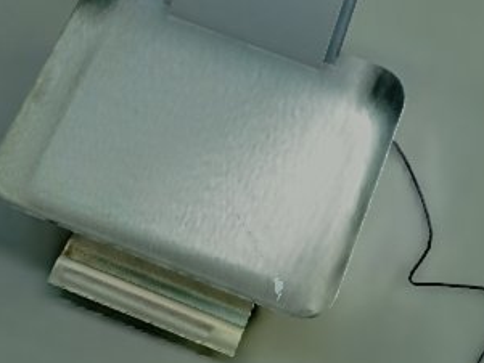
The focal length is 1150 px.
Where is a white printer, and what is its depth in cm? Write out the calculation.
Location: (246, 154)
Endpoints: (50, 52), (377, 183)
Apparent span = √((377 − 50)² + (183 − 52)²) = 352 px
Physical span ≈ 43.0 cm
Distance from the camera = focal length × physical span / apparent span = 1150 × 43.0 / 352 = 140.5 cm
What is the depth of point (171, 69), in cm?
142.2
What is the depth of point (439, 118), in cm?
158.5
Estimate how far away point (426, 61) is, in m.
1.629
